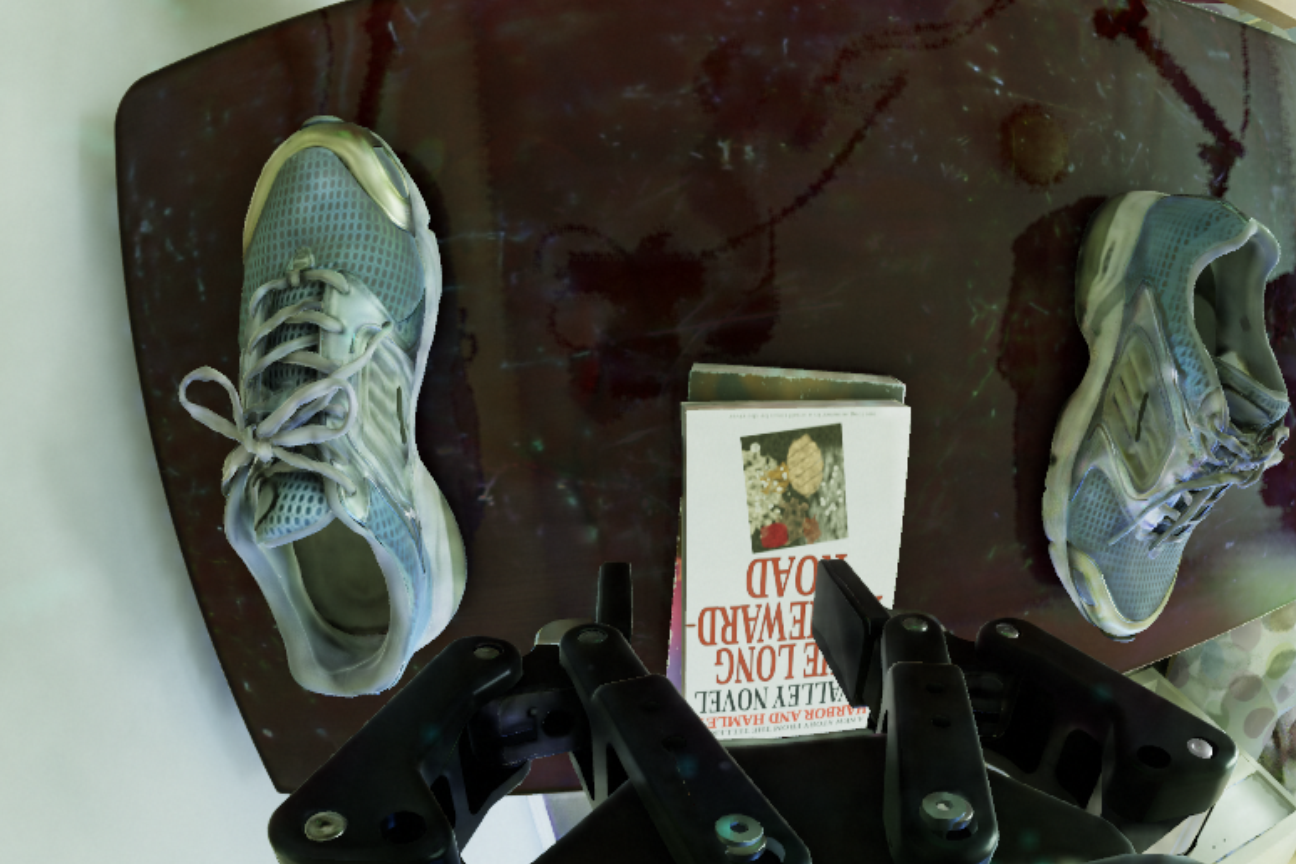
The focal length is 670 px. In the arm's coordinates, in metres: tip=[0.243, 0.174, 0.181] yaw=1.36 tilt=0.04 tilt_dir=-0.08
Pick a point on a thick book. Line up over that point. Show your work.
Thick book: pixel (719, 384)
Where the gripper would land: (670, 441)
Error right in the image ~ 0.018 m
Error up in the image ~ 0.034 m
Image right, in the arm's axes = (cos(yaw), sin(yaw)) = (cos(1.36), sin(1.36)) = (0.209, 0.978)
Image up, in the arm's axes = (-sin(yaw), cos(yaw)) = (-0.978, 0.209)
Move = error right * image right + error up * image up = 0.018 * (0.209, 0.978) + 0.034 * (-0.978, 0.209) = (-0.029, 0.025) m
Goal = tip + move = (0.243, 0.174) + (-0.029, 0.025) = (0.214, 0.199) m
Distance to move = sqrt((-0.029)**2 + 0.025**2) = 0.038 m
Lined up already (within 0.02 m)? 0.038 >= 0.02, so no
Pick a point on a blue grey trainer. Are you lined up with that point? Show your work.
Blue grey trainer: pixel (354, 491)
Where the gripper would land: (670, 441)
Error right in the image ~ -0.124 m
Error up in the image ~ 0.006 m (measured in the arm's xy plane; from this camera angle, the point appears below the landing spot)
Image right, in the arm's axes = (cos(yaw), sin(yaw)) = (cos(1.36), sin(1.36)) = (0.209, 0.978)
Image up, in the arm's axes = (-sin(yaw), cos(yaw)) = (-0.978, 0.209)
Move = error right * image right + error up * image up = -0.124 * (0.209, 0.978) + 0.006 * (-0.978, 0.209) = (-0.032, -0.120) m
Goal = tip + move = (0.243, 0.174) + (-0.032, -0.120) = (0.211, 0.054) m
Distance to move = sqrt((-0.032)**2 + (-0.120)**2) = 0.124 m
Lined up (within 0.02 m)? 0.124 >= 0.02, so no
